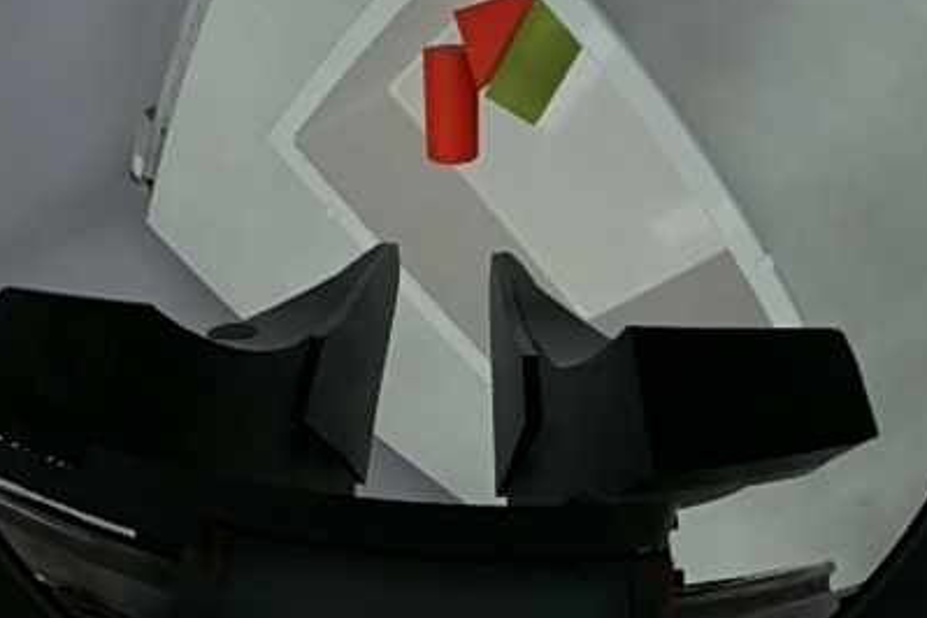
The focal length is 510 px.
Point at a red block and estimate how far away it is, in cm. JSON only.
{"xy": [456, 126], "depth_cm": 21.8}
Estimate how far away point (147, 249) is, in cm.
43.2
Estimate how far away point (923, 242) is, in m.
0.177
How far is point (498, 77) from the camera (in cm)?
21.0
